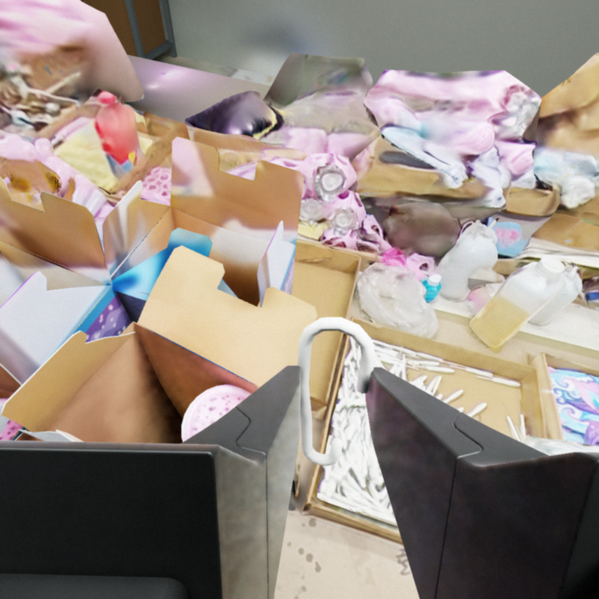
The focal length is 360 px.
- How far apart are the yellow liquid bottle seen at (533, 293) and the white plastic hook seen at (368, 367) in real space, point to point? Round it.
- roughly 67 cm
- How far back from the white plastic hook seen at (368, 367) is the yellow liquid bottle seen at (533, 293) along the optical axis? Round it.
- roughly 54 cm
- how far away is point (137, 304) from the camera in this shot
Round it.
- roughly 30 cm
